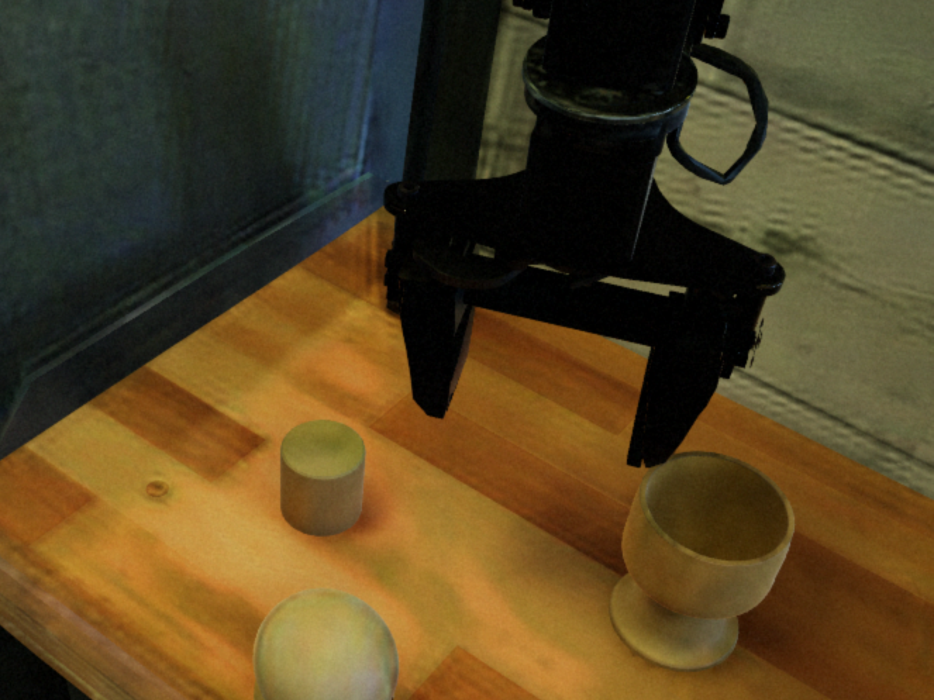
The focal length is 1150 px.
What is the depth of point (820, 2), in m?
0.360
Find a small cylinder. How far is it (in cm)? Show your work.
Location: (337, 485)
Opposite edges: (323, 420), (323, 536)
Apparent size = 536 - 420 = 116 px
True size ≈ 4.0 cm
Distance from the camera = focal length · true size / apparent size = 1150 · 4.0 / 116 = 39.7 cm
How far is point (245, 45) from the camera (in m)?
0.527
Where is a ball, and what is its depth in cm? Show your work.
Location: (326, 664)
Opposite edges: (253, 662), (398, 662)
Apparent size = 398 - 253 = 145 px
True size ≈ 4.0 cm
Distance from the camera = focal length · true size / apparent size = 1150 · 4.0 / 145 = 31.7 cm
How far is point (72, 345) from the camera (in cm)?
51.6
